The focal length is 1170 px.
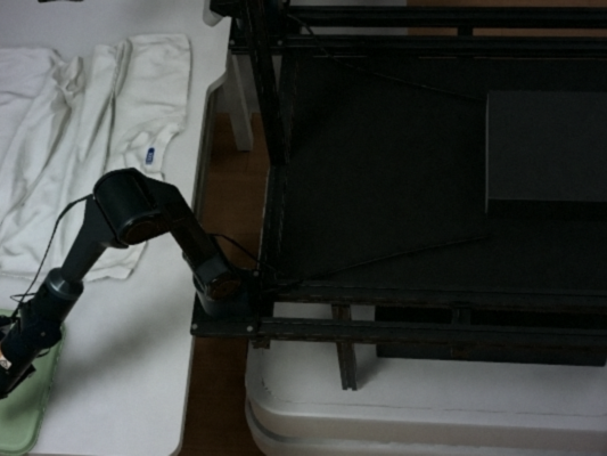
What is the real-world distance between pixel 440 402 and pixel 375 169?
525 millimetres

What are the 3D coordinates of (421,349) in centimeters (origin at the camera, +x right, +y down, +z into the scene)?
(23.8, 24.3, 235.6)

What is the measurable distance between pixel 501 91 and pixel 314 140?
1.156ft

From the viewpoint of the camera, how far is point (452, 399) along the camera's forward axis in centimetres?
235.7

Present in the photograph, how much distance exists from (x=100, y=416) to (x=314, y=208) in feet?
1.72

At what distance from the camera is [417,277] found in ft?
6.65

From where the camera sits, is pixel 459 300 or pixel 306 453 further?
pixel 306 453

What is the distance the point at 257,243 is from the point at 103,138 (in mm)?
815

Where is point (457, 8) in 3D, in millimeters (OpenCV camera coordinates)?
(299, -426, 2281)

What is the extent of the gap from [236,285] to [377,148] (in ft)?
1.47

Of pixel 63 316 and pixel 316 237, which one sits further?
pixel 316 237

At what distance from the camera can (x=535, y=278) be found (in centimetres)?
200.7

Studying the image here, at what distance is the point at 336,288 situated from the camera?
2006mm

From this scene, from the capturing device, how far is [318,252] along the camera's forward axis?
6.779 feet

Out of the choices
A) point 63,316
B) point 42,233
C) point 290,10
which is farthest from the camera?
point 290,10

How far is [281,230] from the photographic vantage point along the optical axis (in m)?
2.09

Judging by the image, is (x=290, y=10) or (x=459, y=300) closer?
(x=459, y=300)

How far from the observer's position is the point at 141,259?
211.4 centimetres

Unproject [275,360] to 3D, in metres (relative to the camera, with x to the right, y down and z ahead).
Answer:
(-0.059, 0.275, 2.429)

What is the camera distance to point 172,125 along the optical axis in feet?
7.35

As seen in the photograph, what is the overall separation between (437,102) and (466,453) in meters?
0.76

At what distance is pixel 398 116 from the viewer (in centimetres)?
219.6

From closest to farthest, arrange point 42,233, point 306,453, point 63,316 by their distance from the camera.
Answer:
point 63,316 < point 42,233 < point 306,453
